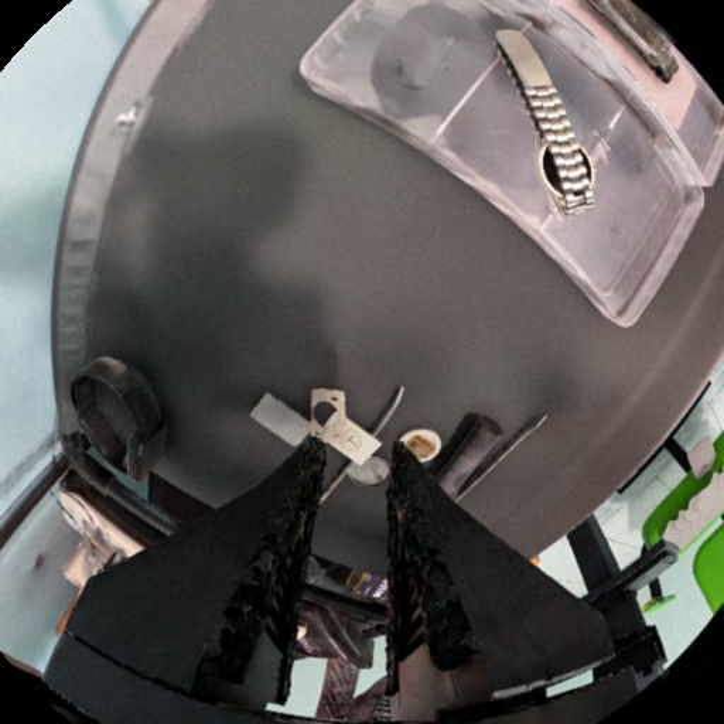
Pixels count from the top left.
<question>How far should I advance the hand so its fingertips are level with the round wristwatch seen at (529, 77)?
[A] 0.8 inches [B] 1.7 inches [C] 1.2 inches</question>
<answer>B</answer>
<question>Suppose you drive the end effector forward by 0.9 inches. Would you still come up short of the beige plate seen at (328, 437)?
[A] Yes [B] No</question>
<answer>A</answer>
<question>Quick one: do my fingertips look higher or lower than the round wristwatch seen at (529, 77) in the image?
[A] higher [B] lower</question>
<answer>B</answer>
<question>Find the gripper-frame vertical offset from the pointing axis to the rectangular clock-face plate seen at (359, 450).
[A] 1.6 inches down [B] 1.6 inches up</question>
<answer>A</answer>
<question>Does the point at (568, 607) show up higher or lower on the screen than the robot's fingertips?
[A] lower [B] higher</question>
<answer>A</answer>
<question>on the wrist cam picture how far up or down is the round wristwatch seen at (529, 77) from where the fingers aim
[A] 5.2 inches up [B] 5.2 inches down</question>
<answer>A</answer>
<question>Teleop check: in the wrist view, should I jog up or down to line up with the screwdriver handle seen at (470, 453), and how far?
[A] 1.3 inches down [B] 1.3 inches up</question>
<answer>A</answer>
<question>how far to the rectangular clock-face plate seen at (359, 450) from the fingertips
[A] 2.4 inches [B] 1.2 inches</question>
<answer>A</answer>
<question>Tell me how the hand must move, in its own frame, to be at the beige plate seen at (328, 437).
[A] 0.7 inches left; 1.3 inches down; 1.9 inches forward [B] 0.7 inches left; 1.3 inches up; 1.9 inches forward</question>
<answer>A</answer>
